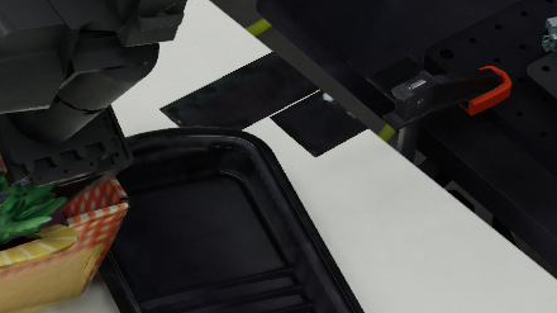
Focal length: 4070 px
<question>Say the depth of the black roasting tray at <206, 276>. Answer in metres.</question>
<answer>2.72</answer>
<question>Based on this photo, what's the distance between pixel <384, 309> and the black roasting tray at <206, 276> in metres?</question>
<answer>0.12</answer>
<question>What depth would a depth sensor at the camera report for pixel <384, 309> in metres?</question>
<answer>2.72</answer>
<question>Looking at this photo, what's the depth of pixel <51, 74> in metres?</question>
<answer>2.43</answer>
<question>Work out how far pixel <180, 159> is from the camera's viewpoint. Answer in metres.</question>
<answer>2.78</answer>
<question>Pixel <404, 279> closer than 1 m to the lens? Write 1 for yes and 0 for no.</question>
<answer>0</answer>
<question>Based on this photo, what's the distance between pixel <103, 186> and pixel <180, 159> in metres?</question>
<answer>0.14</answer>
<question>Guess how far pixel <219, 93> is from the lens. Answer in metres.</question>
<answer>2.86</answer>
